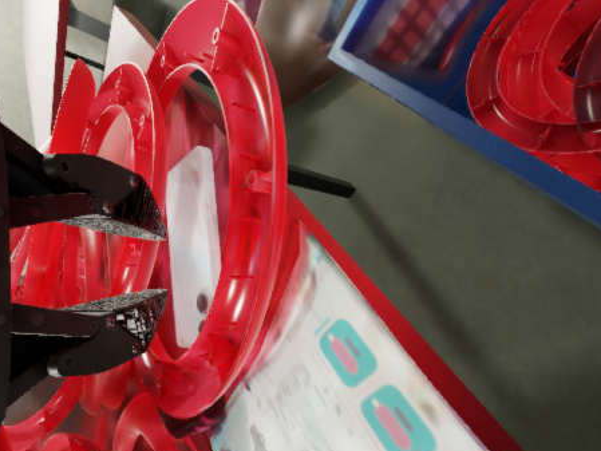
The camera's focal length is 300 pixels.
* **the red ring at 259,134 camera depth:** 17.3 cm.
* **depth separation the spot at pixel 123,83 to the spot at pixel 71,237:** 6.5 cm.
* **camera-to-spot at pixel 277,127 distance:** 13.8 cm.
* **range to the spot at pixel 32,269:** 21.3 cm.
* **camera proximity the spot at pixel 102,117 vs the spot at pixel 44,162:** The spot at pixel 44,162.
* **Euclidean distance the spot at pixel 71,237 to the red ring at 259,134:** 35.3 cm.
